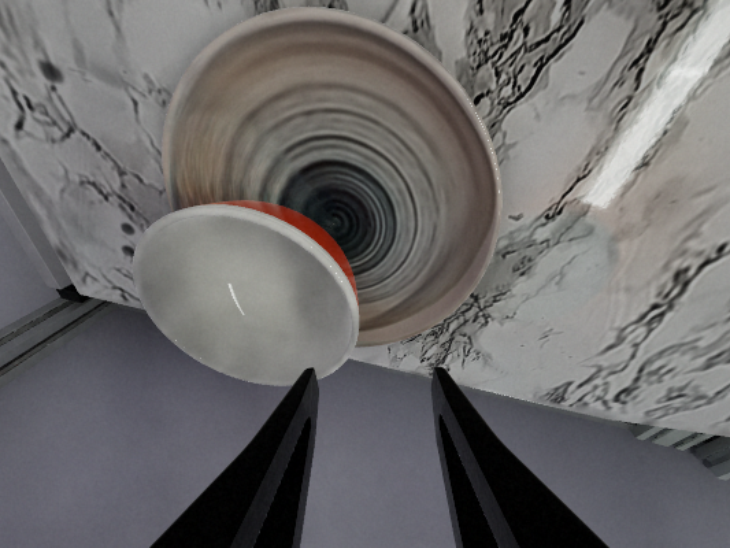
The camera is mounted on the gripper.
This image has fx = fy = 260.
Based on this photo, what's the distance between the surface at 374,369 and the bowl at 270,326 (centimetres)? 16.7 cm
Is the bowl at 270,326 at less than 30 cm from the camera? yes
Depth to the surface at 374,369, please. Measure in centimetres. 31.6 cm
Which sits further from the lens, the surface at 260,365 or the surface at 440,39? the surface at 260,365
